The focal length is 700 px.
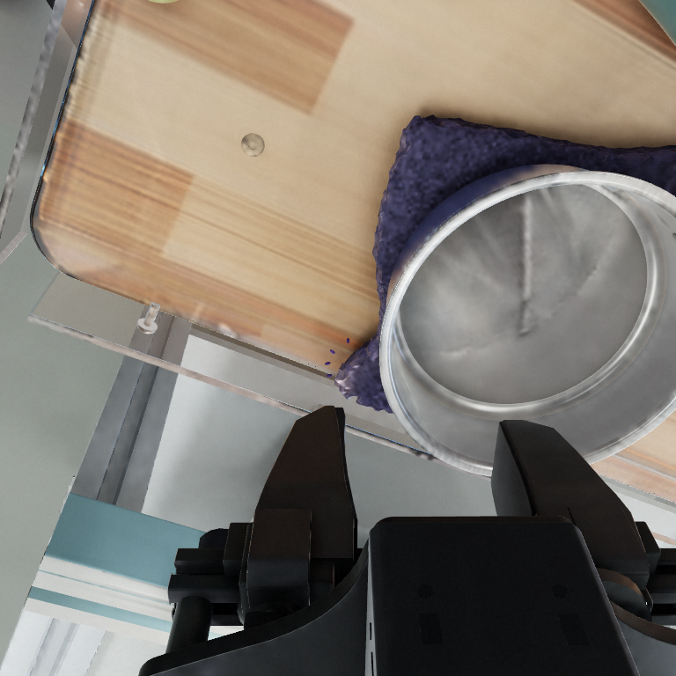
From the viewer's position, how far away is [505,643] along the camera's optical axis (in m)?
0.077

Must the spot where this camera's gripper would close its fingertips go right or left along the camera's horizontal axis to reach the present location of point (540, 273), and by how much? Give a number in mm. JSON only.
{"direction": "right", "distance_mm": 44}

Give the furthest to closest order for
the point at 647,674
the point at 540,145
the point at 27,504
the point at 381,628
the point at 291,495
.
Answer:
the point at 27,504
the point at 540,145
the point at 291,495
the point at 647,674
the point at 381,628

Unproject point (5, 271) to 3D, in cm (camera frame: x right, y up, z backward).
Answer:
(-37.5, 7.5, -79.0)

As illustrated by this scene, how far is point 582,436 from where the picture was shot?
22.6cm

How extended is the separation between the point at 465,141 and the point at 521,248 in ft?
0.126

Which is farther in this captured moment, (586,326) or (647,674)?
(586,326)

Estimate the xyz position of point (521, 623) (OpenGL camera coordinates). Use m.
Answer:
(0.021, -0.032, -0.079)

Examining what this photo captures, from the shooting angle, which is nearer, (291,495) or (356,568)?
(356,568)

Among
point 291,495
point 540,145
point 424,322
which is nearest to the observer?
point 291,495

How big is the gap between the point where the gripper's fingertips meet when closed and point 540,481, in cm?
3.7

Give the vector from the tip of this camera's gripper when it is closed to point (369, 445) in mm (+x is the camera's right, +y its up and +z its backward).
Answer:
(10, -74, -477)

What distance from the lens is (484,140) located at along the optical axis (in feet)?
0.657

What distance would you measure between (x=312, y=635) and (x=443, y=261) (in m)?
0.137

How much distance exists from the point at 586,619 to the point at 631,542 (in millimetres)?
46

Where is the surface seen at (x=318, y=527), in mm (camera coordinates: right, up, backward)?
(-4, -34, -127)

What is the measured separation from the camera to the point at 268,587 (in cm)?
11.7

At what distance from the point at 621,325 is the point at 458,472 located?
466 millimetres

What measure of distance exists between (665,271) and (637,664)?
0.470 ft

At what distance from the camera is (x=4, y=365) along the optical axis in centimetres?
85.4

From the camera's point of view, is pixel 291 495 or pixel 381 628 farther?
pixel 291 495

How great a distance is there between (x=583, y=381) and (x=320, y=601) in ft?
0.537

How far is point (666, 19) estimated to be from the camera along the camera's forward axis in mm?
183

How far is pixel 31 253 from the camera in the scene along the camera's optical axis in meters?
0.780

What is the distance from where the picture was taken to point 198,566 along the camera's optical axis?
13.0cm

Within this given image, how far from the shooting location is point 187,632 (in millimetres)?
117

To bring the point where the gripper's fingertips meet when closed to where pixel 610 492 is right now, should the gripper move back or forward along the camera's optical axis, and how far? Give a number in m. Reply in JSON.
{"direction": "back", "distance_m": 0.034}
